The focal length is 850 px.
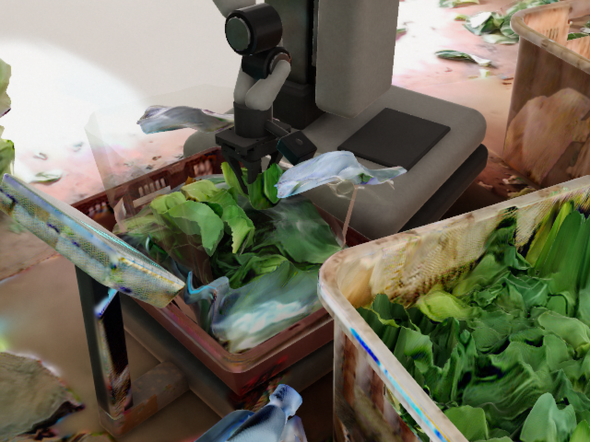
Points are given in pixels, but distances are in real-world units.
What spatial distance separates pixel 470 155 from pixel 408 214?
32.5cm

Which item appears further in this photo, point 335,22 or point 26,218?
point 335,22

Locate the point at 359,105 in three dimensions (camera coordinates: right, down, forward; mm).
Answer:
(122, -217, 1602)

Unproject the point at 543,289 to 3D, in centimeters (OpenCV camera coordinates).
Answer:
(35.8, 9.9, 123.0)

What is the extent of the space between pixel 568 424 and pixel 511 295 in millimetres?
262

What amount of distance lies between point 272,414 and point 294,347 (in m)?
0.243

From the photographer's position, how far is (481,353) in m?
1.133

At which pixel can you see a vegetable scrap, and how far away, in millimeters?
(473, 23), 2664 millimeters

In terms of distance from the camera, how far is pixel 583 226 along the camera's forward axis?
121.4cm

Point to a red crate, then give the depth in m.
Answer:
(239, 368), 1.153 m

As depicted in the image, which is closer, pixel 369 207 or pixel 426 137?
pixel 369 207

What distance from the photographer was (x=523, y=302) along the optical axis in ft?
3.918

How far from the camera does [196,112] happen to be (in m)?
1.305

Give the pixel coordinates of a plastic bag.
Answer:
(159, 127)

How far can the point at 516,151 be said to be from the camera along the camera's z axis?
1.929m

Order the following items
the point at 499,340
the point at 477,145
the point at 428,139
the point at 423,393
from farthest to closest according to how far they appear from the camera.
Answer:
the point at 477,145 → the point at 428,139 → the point at 499,340 → the point at 423,393

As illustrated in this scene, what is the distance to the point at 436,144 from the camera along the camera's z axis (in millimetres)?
1662

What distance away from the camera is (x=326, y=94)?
1603 mm

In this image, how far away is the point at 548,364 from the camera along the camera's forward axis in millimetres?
1097

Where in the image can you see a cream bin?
(357,419)

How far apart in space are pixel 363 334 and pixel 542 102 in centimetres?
98.2
